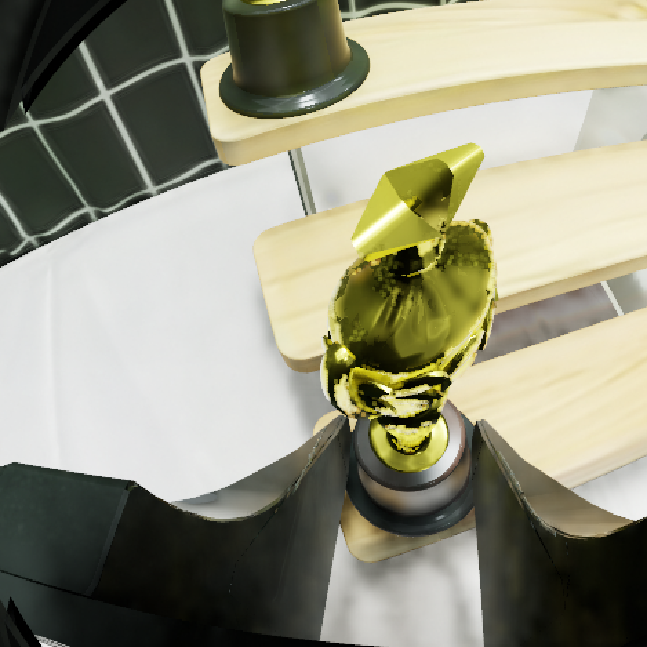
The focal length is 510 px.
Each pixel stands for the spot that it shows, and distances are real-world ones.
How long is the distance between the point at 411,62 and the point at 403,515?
0.147 m

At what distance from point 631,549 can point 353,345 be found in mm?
37

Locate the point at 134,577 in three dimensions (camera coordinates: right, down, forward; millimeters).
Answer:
(-18, 23, 41)

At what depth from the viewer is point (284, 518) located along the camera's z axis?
0.087 metres

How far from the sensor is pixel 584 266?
155mm

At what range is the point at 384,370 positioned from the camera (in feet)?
0.198

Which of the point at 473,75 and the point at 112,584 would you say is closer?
the point at 112,584

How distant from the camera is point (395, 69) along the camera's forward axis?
15.1 centimetres

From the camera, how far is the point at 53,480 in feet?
0.142

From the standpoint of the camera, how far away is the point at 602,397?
0.171 m

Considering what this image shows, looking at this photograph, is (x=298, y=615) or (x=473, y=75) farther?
(x=473, y=75)

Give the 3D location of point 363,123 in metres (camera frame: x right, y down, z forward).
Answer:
(0.011, -0.062, 0.151)

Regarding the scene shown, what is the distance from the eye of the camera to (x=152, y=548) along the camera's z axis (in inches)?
1.77

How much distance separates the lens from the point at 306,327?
160 millimetres

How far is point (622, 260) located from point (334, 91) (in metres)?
0.110

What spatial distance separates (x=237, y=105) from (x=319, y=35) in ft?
0.109

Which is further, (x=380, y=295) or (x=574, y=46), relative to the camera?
(x=574, y=46)
